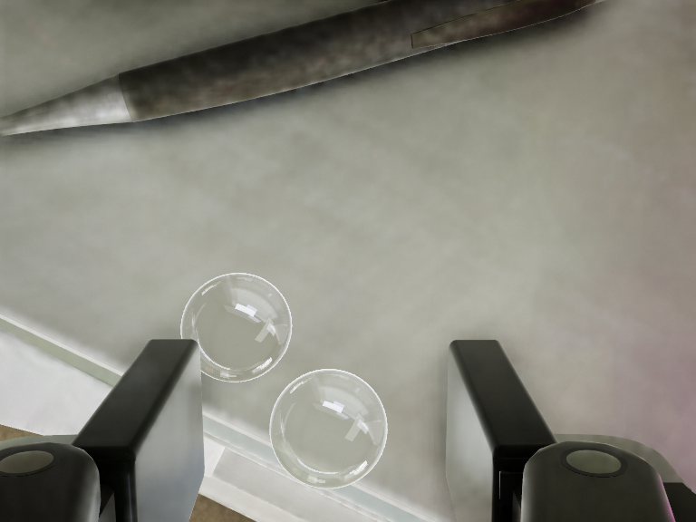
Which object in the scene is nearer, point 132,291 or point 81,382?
point 132,291

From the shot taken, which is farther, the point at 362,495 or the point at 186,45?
the point at 362,495

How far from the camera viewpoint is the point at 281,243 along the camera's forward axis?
14.8 cm

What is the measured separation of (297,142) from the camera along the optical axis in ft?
0.51

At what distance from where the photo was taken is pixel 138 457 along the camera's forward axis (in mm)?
81

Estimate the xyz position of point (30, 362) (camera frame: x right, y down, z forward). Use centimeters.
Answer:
(-11.1, 3.6, 28.4)

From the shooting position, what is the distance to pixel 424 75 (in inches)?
6.23

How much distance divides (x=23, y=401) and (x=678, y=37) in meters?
0.24

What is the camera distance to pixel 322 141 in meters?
0.15

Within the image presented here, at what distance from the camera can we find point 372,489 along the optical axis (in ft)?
0.45

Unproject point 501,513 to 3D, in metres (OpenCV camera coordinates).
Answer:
(0.015, 0.025, 0.080)

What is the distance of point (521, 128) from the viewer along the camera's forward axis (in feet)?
0.51

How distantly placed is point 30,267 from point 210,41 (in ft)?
0.18

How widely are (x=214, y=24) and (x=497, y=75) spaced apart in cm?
5.7

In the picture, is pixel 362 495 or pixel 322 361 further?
pixel 362 495

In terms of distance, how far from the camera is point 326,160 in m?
0.15

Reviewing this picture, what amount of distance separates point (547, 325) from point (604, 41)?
0.06 meters
